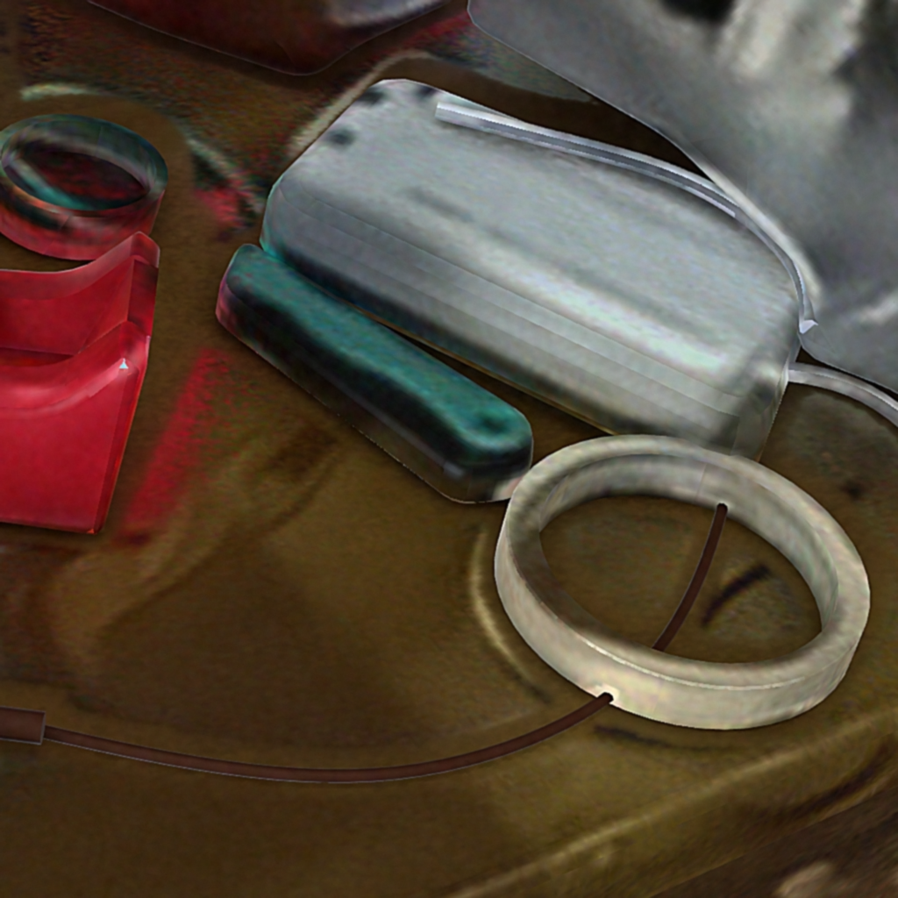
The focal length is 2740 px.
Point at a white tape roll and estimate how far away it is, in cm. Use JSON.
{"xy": [663, 473], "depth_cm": 68.5}
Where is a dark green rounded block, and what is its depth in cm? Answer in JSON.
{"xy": [280, 312], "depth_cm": 69.4}
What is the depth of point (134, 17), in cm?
78.4
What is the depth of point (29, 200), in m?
0.705
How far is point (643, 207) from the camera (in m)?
0.741
